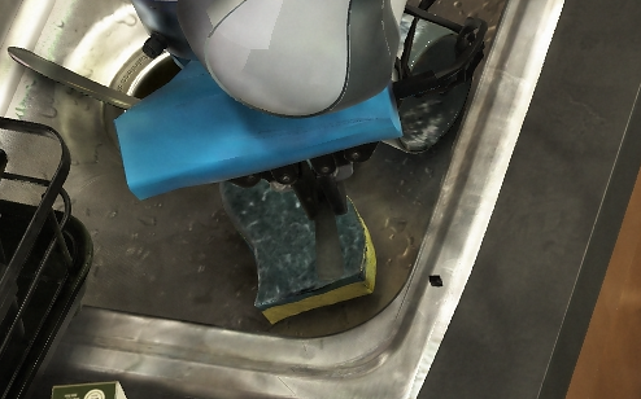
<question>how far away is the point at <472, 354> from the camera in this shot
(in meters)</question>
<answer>approx. 1.7 m</answer>
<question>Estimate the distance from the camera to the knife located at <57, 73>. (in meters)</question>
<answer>approx. 2.0 m</answer>
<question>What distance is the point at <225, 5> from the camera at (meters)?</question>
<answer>approx. 1.4 m</answer>
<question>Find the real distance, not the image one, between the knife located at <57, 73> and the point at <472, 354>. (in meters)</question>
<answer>approx. 0.4 m</answer>
